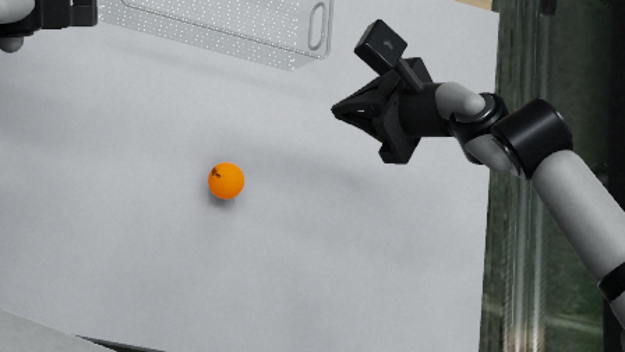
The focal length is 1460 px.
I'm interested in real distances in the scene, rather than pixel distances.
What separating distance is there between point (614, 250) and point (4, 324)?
613mm

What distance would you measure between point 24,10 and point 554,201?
52.3 centimetres

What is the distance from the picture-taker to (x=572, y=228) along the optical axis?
4.513ft

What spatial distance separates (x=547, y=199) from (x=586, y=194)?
0.125ft

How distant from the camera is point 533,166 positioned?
139.3 cm

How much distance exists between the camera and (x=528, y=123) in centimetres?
139.0

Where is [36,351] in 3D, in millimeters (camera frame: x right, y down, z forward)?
(-184, 117, 973)

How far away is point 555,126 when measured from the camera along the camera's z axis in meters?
1.387

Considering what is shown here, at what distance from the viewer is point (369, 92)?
1.534 m

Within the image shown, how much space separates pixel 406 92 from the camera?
4.962 feet

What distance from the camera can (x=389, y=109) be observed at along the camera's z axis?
1499mm

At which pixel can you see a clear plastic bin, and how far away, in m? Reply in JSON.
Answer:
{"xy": [239, 16], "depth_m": 1.678}

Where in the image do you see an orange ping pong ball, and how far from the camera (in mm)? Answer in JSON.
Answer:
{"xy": [222, 178], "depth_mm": 1588}

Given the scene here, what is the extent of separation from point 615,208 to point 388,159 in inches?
10.36

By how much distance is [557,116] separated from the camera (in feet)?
4.557

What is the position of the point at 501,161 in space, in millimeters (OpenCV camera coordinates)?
(181, -14, 1402)
